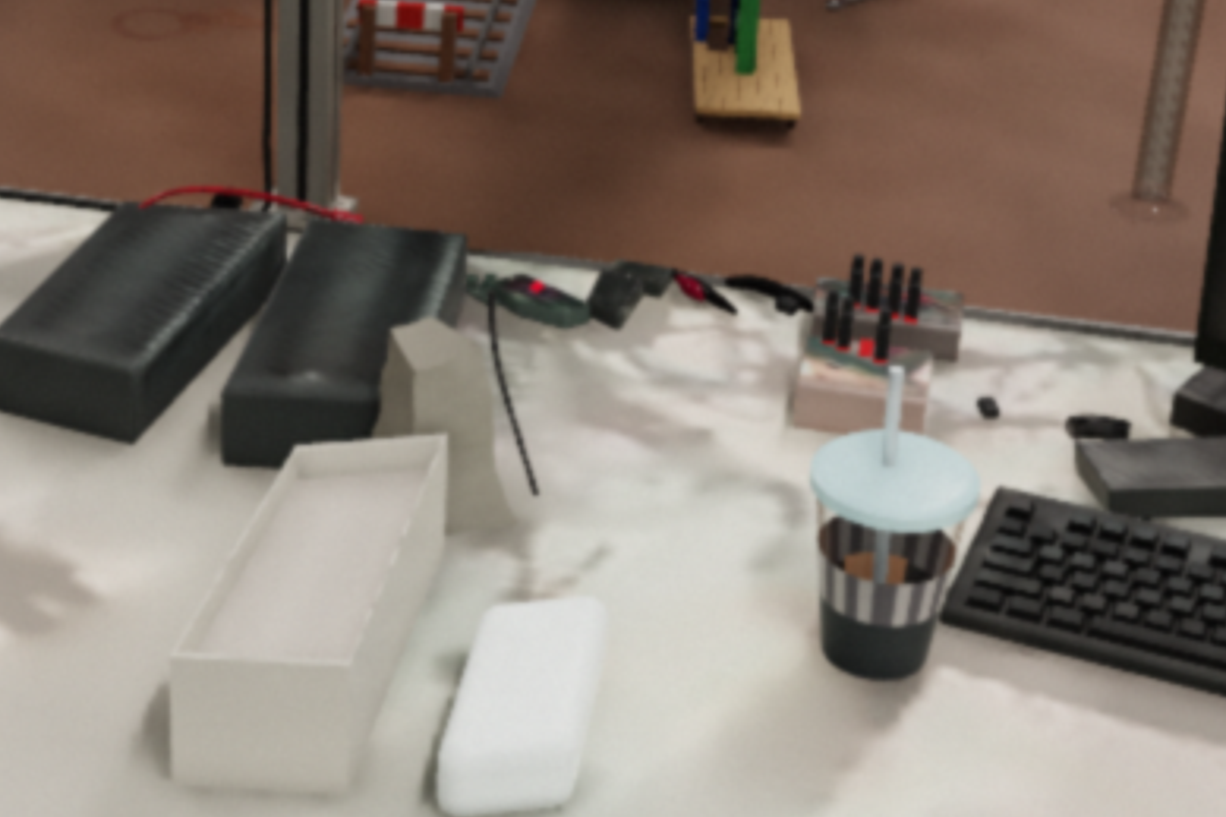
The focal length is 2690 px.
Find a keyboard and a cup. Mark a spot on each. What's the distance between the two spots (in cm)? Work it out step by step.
Keyboard: at (1180, 635), depth ≈ 155.4 cm
Cup: at (877, 572), depth ≈ 148.7 cm
Offset in the image plane ≈ 19.2 cm
Depth offset = 155.4 − 148.7 = 6.7 cm
Total distance = √(offset in the image plane² + depth offset²) = √(19.2² + 6.7²) = 20.3 cm
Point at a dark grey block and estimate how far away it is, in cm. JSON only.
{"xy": [1180, 493], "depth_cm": 168.9}
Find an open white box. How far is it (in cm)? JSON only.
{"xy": [285, 711], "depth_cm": 140.9}
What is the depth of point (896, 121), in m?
2.218
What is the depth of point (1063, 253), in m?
2.008
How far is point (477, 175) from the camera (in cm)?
210.6
